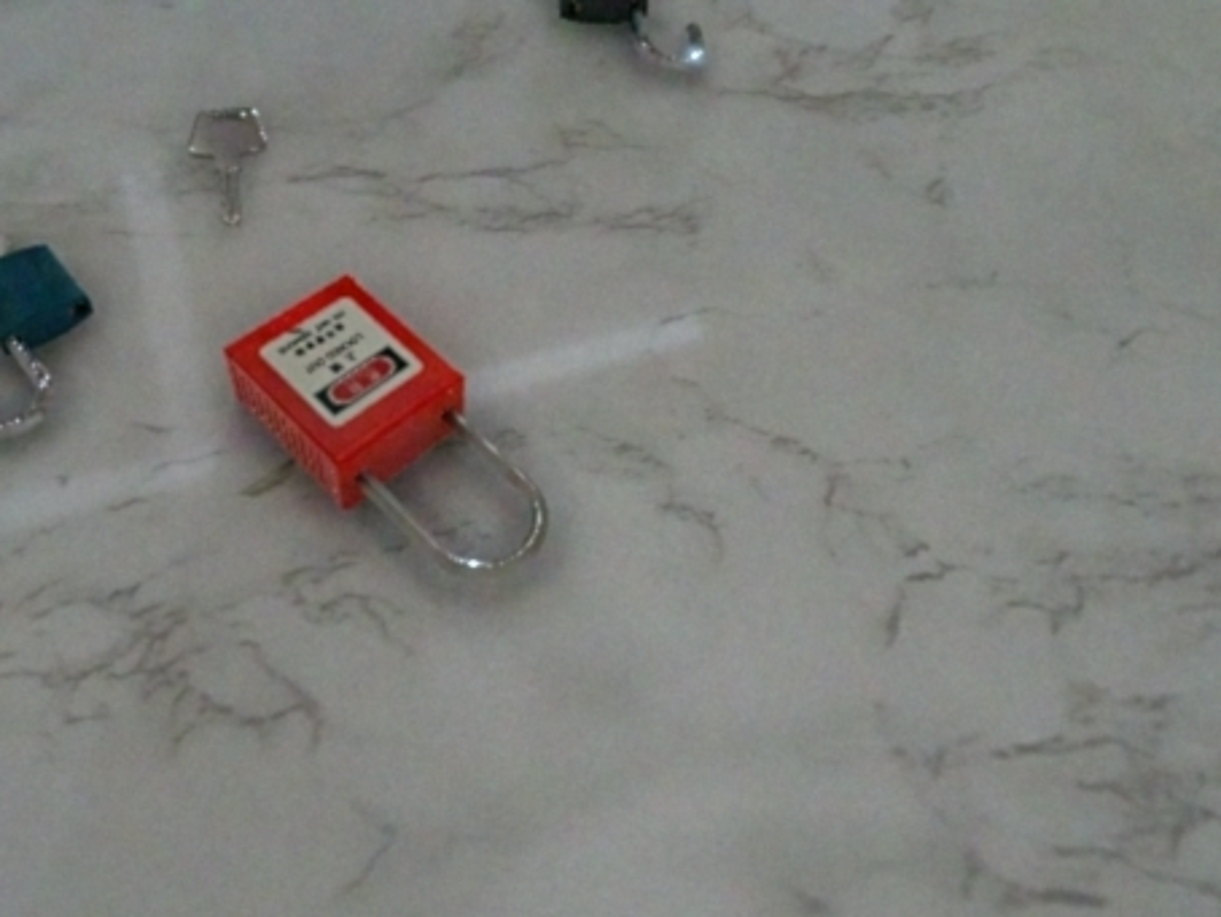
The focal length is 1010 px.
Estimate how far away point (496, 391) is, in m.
0.263
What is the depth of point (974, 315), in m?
0.290
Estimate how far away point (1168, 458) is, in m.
0.263
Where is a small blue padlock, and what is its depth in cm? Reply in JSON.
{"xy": [14, 302], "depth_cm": 25.7}
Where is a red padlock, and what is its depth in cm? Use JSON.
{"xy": [380, 380], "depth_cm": 23.7}
